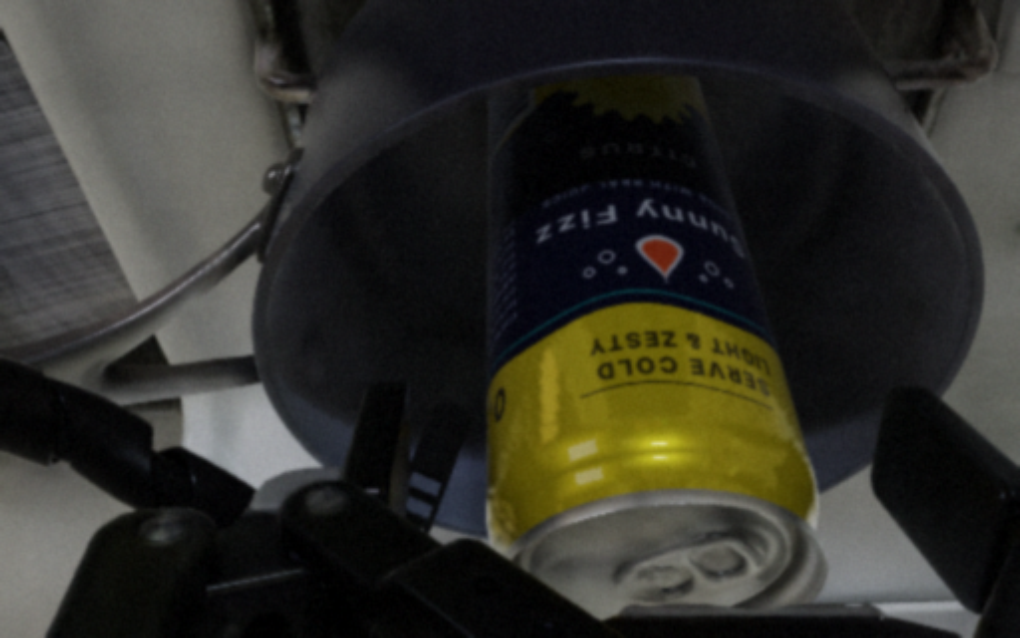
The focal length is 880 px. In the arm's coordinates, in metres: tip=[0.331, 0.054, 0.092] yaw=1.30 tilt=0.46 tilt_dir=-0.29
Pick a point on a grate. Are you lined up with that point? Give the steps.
Grate: at (947, 64)
Going straight down, the gripper lands at: (593, 115)
Gap right in the image ≈ 0.099 m
Gap up in the image ≈ 0.009 m
Image right, in the arm's axes = (cos(yaw), sin(yaw)) = (cos(1.30), sin(1.30)) = (0.267, 0.964)
Image up, in the arm's axes = (-sin(yaw), cos(yaw)) = (-0.964, 0.267)
Move = gap right × image right + gap up × image up = 0.099 × (0.267, 0.964) + 0.009 × (-0.964, 0.267) = (0.018, 0.098) m
New position = tip + move = (0.331, 0.054) + (0.018, 0.098) = (0.349, 0.152) m
Distance to move = √(0.018² + 0.098²) = 0.100 m
Lined up (within 0.02 m)? 0.100 ≥ 0.02, so no
